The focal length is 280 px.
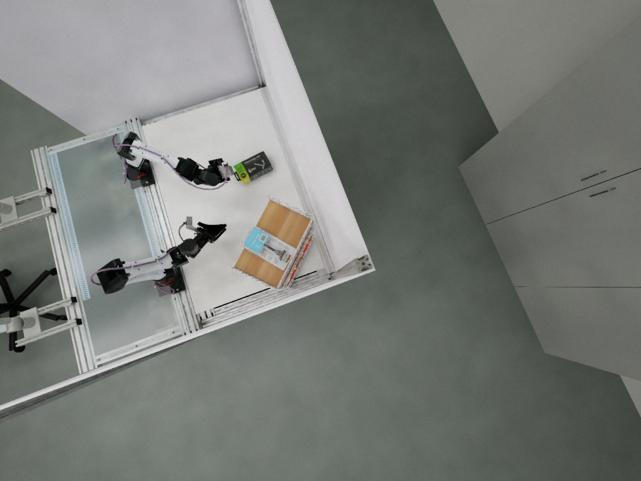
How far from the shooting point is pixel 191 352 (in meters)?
2.130

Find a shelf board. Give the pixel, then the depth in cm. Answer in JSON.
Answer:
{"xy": [273, 217], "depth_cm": 109.5}

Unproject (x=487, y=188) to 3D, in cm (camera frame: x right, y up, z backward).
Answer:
(126.6, 39.1, -213.6)

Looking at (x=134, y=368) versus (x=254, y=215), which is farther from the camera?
(x=134, y=368)

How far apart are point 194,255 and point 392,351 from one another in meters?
1.615

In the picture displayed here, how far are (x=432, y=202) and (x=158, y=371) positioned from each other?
2504 millimetres

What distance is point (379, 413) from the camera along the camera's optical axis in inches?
81.85

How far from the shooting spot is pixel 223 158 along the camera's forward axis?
5.159ft

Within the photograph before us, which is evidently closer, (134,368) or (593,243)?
(593,243)

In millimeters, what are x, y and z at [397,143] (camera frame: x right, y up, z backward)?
(661, 827, -2416)

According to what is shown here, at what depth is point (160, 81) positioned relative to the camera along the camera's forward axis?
1.439 meters

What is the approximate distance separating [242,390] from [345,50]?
2.973 meters

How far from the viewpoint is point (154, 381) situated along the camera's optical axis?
2.094 meters

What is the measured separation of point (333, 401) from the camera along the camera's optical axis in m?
2.088

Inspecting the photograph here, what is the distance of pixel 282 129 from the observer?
1625 millimetres

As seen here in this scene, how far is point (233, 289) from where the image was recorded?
1460 millimetres

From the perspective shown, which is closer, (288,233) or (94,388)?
(288,233)

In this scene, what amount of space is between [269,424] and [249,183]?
173.0 centimetres
